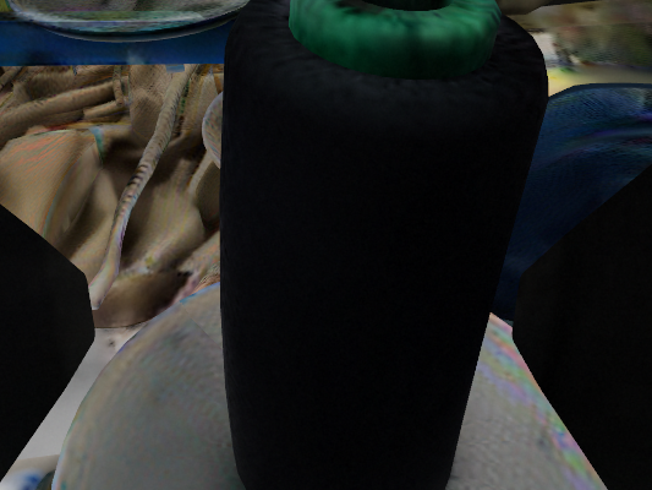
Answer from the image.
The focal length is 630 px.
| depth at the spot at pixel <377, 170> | 7 cm |
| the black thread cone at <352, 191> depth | 7 cm |
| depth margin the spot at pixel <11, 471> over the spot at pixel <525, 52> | 9 cm |
